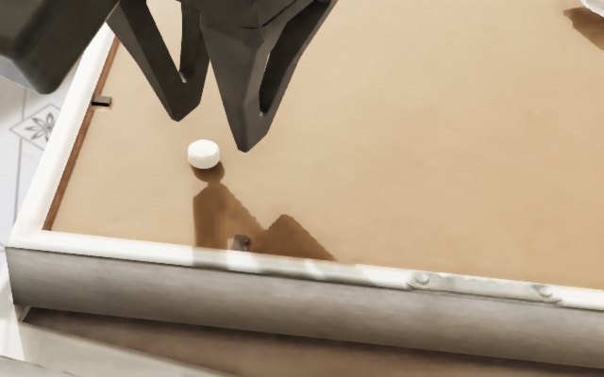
How wide is the short white cylinder from the gripper's point of view? Reply in plain English.
Answer:
To grasp the short white cylinder, the gripper must open about 1.1 cm.
